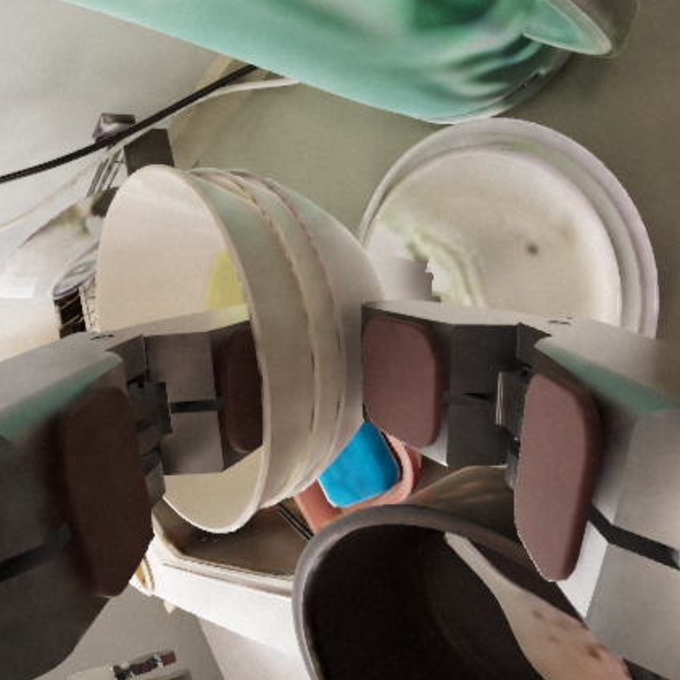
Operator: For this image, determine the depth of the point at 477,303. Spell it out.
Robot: Twenty-five centimetres.
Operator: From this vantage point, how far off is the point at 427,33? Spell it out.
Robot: Seventeen centimetres.
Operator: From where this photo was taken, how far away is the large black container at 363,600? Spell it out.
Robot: Thirty centimetres.
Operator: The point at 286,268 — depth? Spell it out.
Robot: Thirteen centimetres.
